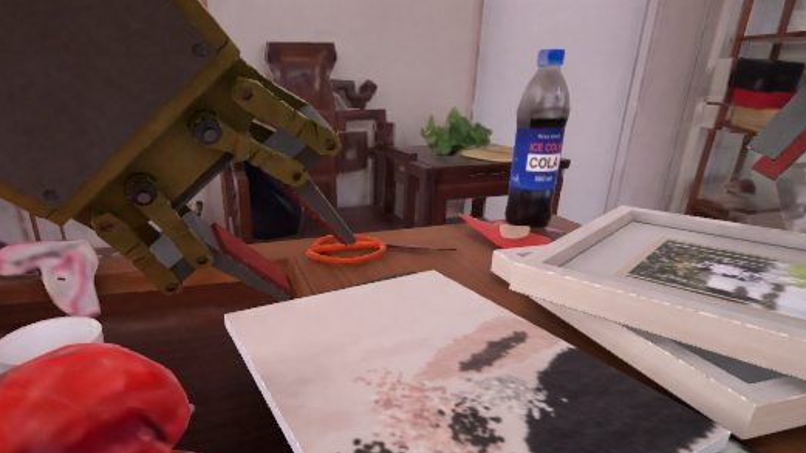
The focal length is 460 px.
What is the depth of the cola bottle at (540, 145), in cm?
56.8
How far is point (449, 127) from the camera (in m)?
1.545
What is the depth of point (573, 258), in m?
0.410
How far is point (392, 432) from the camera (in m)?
0.244
